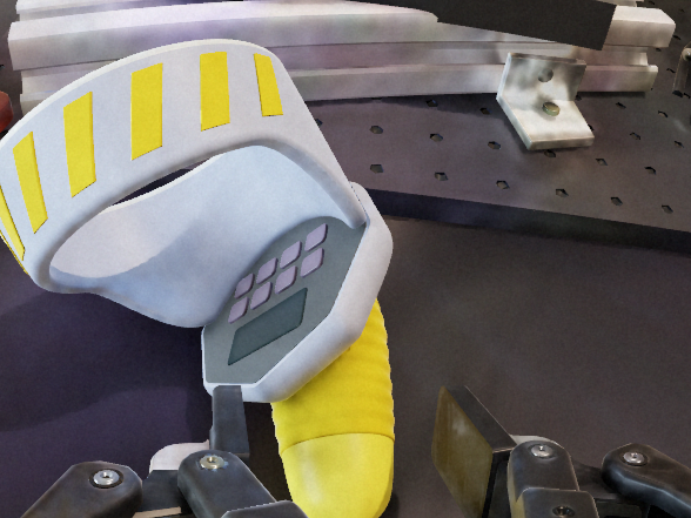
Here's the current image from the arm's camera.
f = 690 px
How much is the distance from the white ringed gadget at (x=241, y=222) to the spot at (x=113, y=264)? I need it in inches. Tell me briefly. About 1.6 inches.
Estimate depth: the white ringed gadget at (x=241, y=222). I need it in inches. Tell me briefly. Around 8.2 inches.
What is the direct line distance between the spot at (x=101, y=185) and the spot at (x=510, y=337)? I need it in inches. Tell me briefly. Best guess: 6.0 inches.
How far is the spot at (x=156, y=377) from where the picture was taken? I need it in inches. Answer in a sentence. It's about 8.0 inches away.
